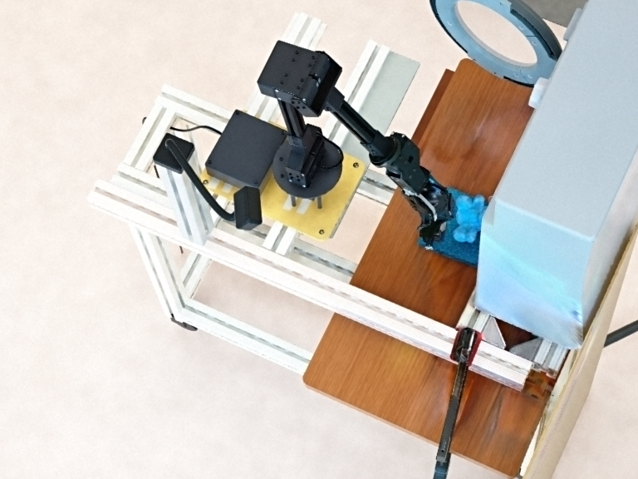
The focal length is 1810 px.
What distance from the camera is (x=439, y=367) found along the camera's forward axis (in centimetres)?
266.3

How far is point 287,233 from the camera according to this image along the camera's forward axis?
271.0 centimetres

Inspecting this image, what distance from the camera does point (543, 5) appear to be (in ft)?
12.10

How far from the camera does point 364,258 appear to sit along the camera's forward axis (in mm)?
2730

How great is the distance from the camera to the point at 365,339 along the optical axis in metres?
2.68

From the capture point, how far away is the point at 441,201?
256.8 cm

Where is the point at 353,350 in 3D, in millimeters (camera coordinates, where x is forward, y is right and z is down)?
(2679, 51, 164)

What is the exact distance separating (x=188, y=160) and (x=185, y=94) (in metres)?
0.44

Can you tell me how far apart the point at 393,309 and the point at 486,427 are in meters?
0.22

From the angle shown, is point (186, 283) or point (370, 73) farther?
point (186, 283)

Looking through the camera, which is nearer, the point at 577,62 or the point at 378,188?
the point at 577,62

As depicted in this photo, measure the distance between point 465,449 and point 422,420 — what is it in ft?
0.25

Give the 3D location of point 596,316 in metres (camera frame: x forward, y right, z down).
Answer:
(2.512, 0.385, 0.106)

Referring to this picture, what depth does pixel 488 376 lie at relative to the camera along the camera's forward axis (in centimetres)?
264.5

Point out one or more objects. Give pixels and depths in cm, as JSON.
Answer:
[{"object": "blue plush toy", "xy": [466, 215], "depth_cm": 271.2}]

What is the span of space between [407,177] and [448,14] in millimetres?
288

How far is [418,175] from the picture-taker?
2526mm

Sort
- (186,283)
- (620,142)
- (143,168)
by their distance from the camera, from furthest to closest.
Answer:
(186,283)
(143,168)
(620,142)
